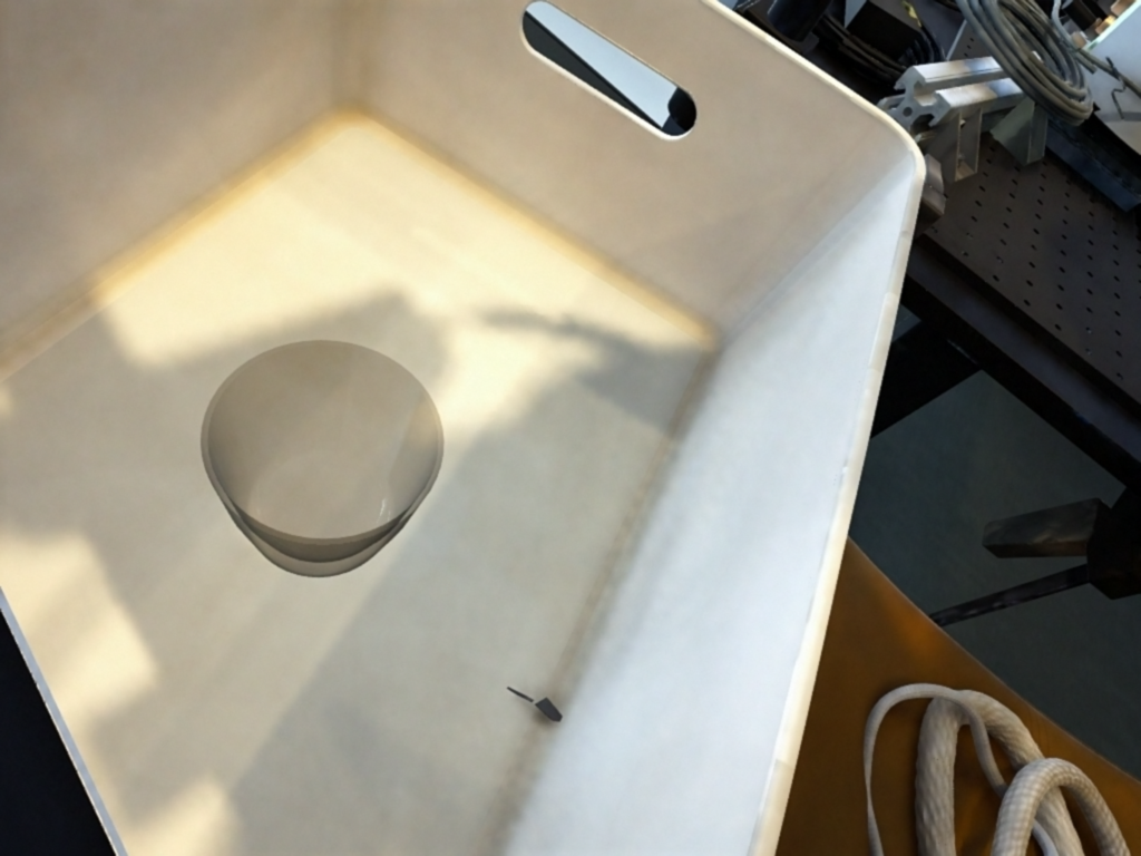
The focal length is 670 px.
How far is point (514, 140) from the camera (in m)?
0.376
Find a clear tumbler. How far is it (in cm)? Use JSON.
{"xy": [330, 487], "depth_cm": 27.9}
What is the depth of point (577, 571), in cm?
31.4
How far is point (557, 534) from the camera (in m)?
0.320
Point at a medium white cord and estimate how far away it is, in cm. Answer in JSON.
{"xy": [1001, 788], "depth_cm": 37.0}
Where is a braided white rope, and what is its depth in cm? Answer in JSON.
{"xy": [1027, 798], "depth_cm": 34.7}
